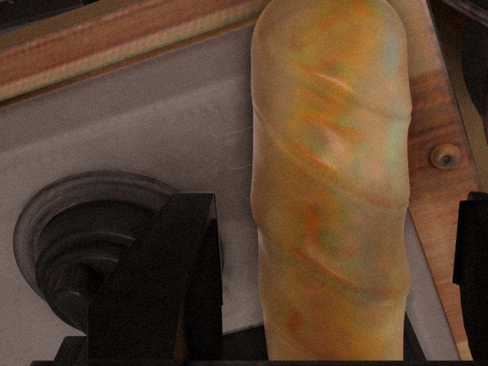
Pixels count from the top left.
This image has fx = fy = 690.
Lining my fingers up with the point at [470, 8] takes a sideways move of 29 millimetres to the right.
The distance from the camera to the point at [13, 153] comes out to 150 millimetres.
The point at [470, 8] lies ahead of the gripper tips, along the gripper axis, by 29 millimetres.
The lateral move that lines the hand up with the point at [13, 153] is 72 millimetres to the left.
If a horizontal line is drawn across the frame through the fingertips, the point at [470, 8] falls above it.
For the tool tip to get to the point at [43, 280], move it 67 millimetres to the left, 17 millimetres down and 7 millimetres forward.
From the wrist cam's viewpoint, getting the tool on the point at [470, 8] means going up.
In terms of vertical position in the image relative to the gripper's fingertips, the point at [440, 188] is further up.
